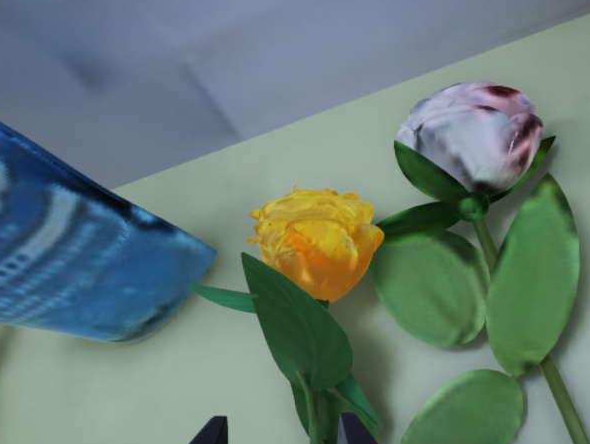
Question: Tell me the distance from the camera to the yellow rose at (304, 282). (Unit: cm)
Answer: 17.5cm

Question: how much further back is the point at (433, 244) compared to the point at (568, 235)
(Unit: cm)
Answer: 3.0cm

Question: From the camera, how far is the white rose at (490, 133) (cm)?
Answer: 16.3cm

